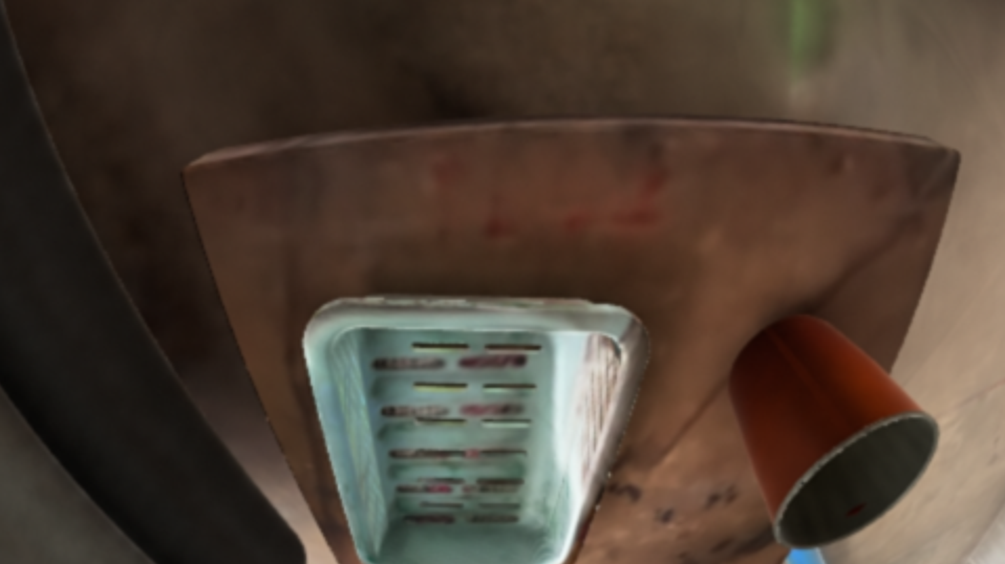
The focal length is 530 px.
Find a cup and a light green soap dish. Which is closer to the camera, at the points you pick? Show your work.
Cup: pixel (834, 409), depth ≈ 12.4 cm
Light green soap dish: pixel (366, 334), depth ≈ 16.7 cm
Compare the depths: 12.4 < 16.7
Answer: cup
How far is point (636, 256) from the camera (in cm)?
15.7
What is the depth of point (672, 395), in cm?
18.7
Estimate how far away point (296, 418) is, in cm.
19.2
